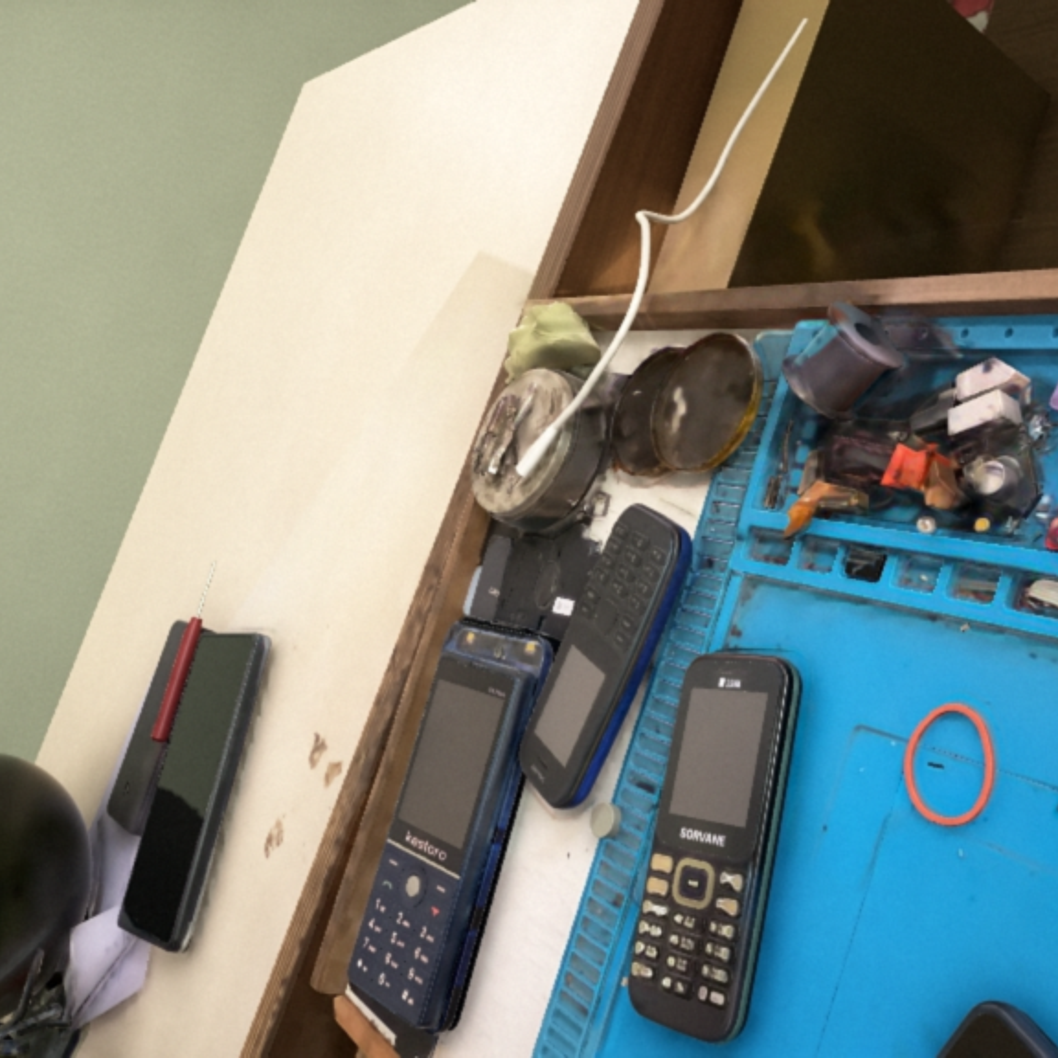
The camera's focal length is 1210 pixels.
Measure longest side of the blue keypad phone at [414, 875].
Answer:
13.6 cm
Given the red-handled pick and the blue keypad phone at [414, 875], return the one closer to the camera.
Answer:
the blue keypad phone
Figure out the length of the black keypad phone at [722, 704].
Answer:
11.2 cm
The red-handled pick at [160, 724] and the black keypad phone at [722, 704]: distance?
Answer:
44.6 cm
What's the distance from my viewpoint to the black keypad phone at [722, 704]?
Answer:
37.5 cm
